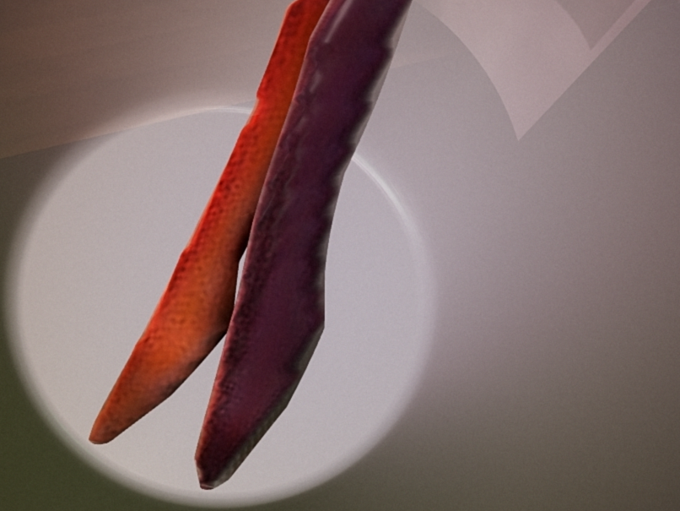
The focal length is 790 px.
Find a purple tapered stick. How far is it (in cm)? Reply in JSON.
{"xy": [369, 32], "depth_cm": 23.2}
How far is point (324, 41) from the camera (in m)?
0.231
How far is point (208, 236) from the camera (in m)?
0.254
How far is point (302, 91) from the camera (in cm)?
23.4
